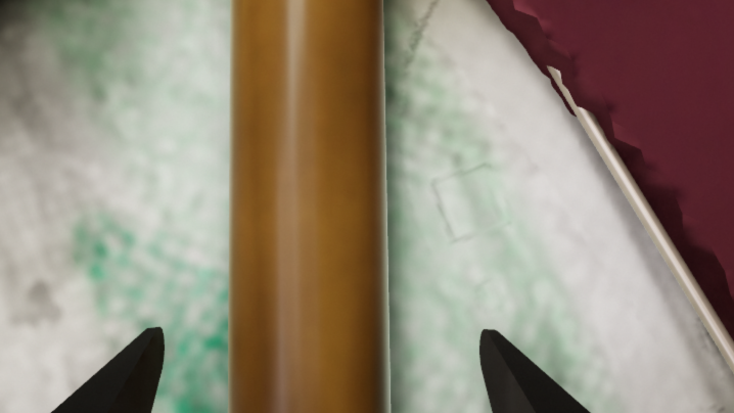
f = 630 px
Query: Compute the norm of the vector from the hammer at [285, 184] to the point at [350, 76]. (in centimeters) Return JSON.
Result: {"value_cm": 2.0}
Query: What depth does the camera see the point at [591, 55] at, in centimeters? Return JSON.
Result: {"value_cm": 11.5}
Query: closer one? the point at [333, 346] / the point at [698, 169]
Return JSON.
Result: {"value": "point at [333, 346]"}
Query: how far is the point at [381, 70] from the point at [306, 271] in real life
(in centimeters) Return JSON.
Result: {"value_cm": 3.6}
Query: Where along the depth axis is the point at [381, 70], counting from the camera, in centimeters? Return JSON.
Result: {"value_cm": 10.4}
